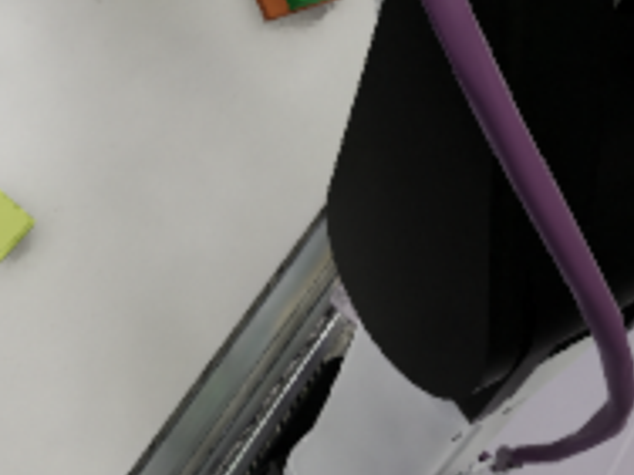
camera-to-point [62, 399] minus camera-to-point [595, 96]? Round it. 34 cm
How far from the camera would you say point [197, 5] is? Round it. 59 cm
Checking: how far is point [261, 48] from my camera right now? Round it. 61 cm
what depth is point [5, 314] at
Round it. 51 cm
